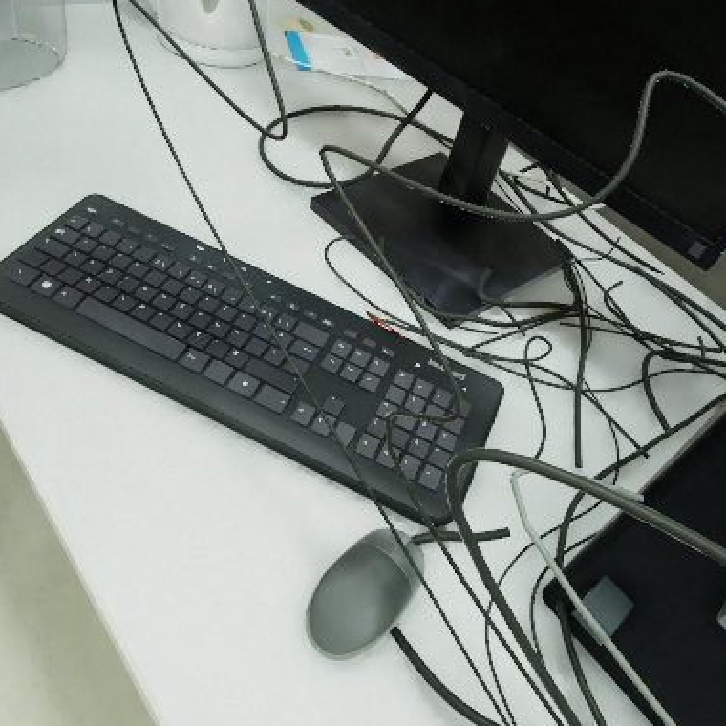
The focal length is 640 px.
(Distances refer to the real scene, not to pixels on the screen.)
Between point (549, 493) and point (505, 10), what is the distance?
42.7 cm

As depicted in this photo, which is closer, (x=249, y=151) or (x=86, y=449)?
(x=86, y=449)

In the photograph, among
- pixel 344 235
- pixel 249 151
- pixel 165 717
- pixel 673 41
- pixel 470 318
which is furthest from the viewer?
pixel 249 151

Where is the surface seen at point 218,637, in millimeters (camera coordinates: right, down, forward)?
(-93, 178, 443)

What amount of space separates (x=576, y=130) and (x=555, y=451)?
0.293 metres

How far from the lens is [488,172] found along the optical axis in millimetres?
754

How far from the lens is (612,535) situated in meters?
0.406

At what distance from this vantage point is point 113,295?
1.899 ft

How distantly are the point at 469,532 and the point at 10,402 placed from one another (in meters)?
0.387

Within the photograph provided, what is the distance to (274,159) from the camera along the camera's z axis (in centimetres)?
80.0

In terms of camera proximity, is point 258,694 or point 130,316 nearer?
point 258,694

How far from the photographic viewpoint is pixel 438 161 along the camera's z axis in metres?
0.854

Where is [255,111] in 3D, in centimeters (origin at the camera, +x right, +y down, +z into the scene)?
(-14.7, -34.7, 86.2)

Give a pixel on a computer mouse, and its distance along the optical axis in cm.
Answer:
[360, 618], 43.3 cm

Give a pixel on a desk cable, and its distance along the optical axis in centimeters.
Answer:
(283, 117), 28.4 centimeters

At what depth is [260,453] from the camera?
534mm

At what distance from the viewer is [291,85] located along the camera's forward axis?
3.053ft

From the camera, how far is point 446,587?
0.493 m

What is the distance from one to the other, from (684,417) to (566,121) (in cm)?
33.7
